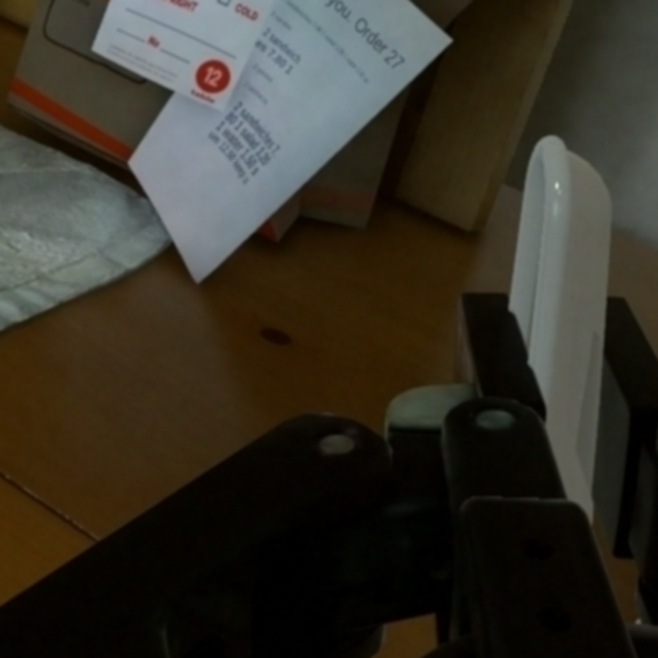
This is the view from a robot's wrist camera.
distance between the white paper slip at (304,80) and pixel (242,270) = 75 mm
depth of the white paper slip at (304,80) = 403 mm
camera distance difference pixel (398,197) vs pixel (251,406) = 198 mm
depth at pixel (617,65) = 583 mm
